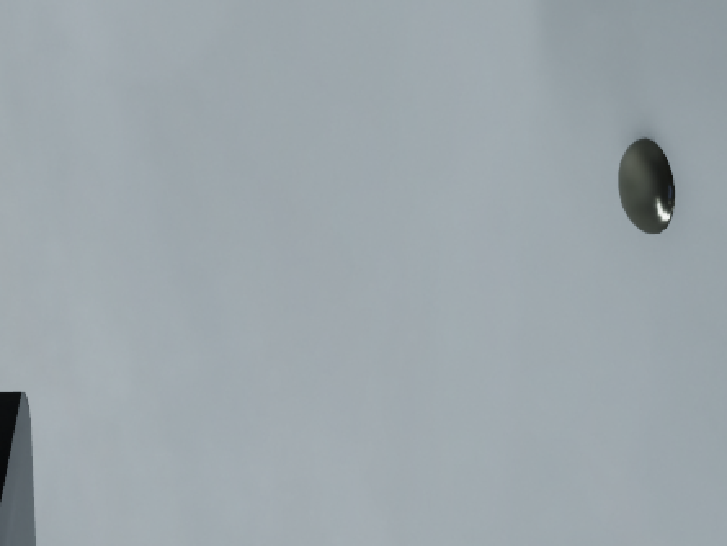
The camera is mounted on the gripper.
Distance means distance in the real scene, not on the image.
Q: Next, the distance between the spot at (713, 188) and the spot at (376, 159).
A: ~7.3cm.
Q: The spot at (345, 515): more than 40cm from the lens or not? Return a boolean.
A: False
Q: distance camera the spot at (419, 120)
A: ~20.8cm.
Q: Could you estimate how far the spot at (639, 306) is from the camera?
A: ~16.9cm.
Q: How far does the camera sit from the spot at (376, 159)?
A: ~22.2cm.
